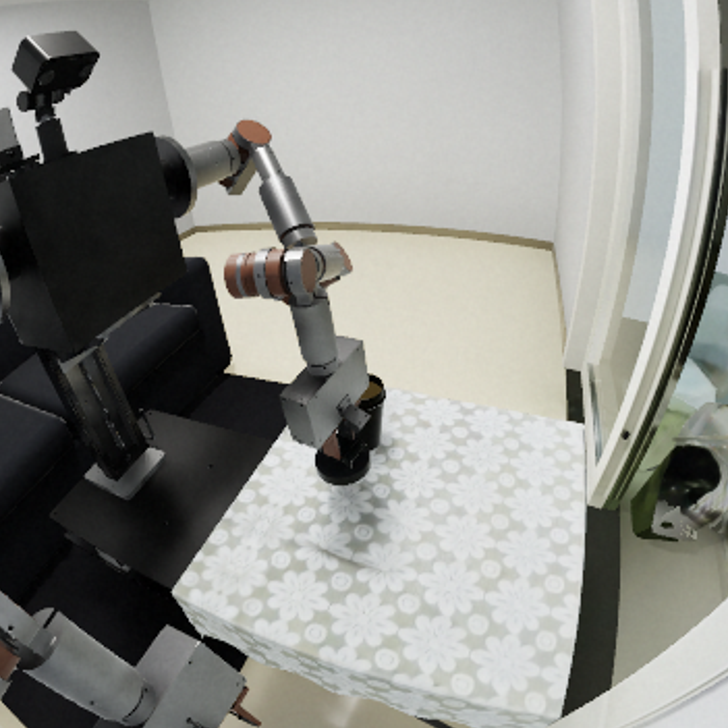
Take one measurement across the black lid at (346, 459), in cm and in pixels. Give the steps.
Physical size: about 8.8 cm
Edges: (315, 459), (371, 459)
Size in the image = 371 - 315 = 56 px
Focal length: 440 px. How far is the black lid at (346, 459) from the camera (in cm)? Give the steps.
Depth = focal length * physical size / size in the image = 440 * 8.8 / 56 = 69.1 cm
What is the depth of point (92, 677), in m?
0.22
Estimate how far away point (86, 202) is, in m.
0.53
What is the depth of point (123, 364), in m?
1.45
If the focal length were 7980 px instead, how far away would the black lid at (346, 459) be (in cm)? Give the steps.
Depth = focal length * physical size / size in the image = 7980 * 8.8 / 56 = 1254.0 cm
